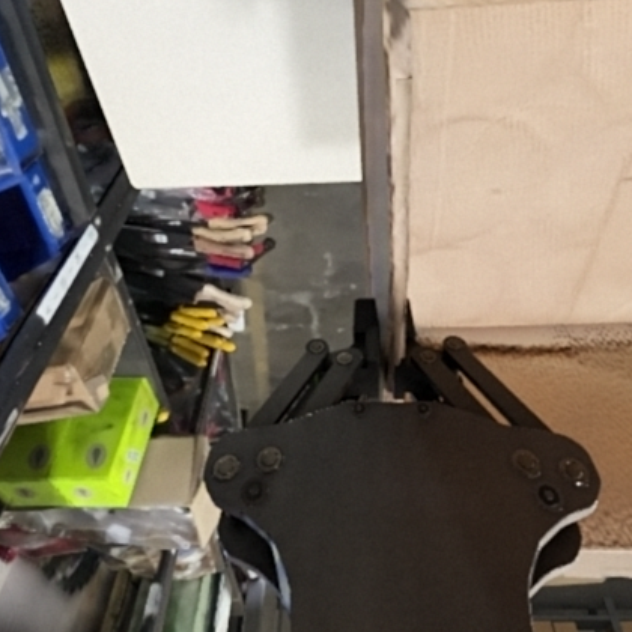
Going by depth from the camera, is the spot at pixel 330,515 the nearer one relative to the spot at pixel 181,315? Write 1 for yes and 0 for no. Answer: 1
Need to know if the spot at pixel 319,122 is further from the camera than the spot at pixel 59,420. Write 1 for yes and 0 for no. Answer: 0
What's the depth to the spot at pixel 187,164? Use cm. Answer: 58.1 centimetres
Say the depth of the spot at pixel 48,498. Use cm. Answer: 104.2 centimetres
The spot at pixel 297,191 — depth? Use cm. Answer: 142.2 centimetres
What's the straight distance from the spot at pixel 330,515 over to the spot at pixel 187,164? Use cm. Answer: 55.6 centimetres
